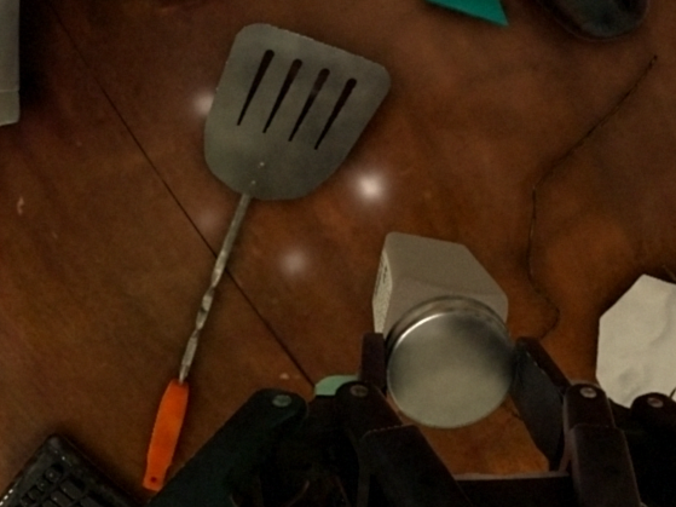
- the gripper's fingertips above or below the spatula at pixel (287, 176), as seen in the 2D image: below
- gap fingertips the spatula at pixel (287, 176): 0.125 metres
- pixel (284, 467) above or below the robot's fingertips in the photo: below
